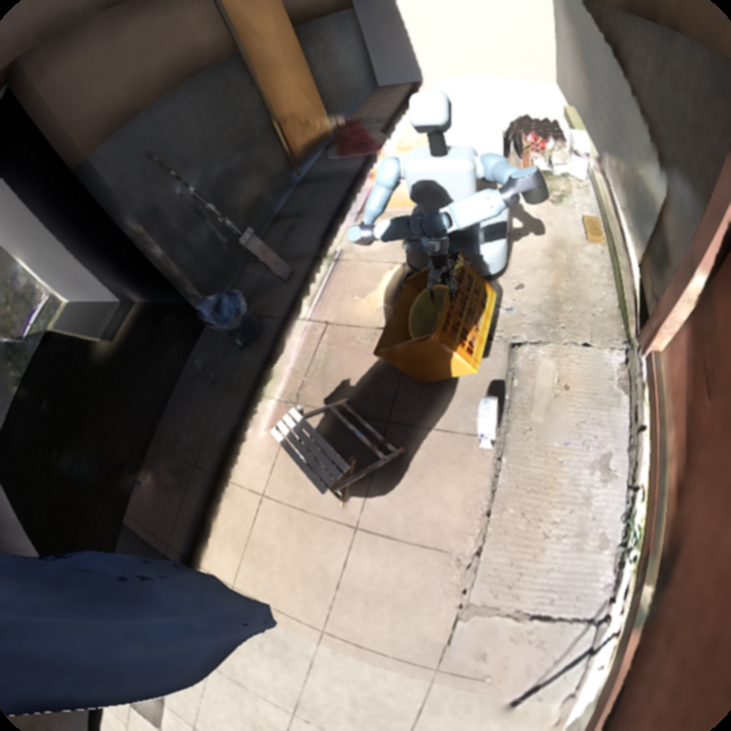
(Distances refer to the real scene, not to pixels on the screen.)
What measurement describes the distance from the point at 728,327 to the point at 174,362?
9.602 feet

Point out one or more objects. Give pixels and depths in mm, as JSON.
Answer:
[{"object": "small white appliance", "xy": [486, 406], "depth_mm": 1236}, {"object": "bin", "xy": [216, 306], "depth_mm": 1969}, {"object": "slatted seat", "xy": [305, 454], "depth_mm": 1275}, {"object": "flat mop", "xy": [260, 250], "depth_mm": 2076}]

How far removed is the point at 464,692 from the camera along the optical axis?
866 mm

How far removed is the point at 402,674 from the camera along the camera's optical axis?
976 millimetres

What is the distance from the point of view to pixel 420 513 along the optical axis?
4.292 feet

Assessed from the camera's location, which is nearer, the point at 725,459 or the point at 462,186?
the point at 725,459

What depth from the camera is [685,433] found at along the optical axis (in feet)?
2.867

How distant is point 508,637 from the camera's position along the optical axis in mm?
938

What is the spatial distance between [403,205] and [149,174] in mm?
1732

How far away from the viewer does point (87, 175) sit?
4.084 ft

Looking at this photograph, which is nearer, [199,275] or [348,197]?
[199,275]

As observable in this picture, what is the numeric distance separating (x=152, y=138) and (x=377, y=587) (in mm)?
2595

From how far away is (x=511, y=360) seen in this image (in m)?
1.515

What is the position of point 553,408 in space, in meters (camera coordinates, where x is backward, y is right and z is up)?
(-1.337, 0.810, -0.185)

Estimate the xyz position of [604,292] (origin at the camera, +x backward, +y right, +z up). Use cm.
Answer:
(-158.2, 133.2, 40.4)

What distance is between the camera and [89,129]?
107.6cm

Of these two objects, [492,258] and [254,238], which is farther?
[254,238]

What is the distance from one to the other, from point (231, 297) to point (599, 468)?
2131mm
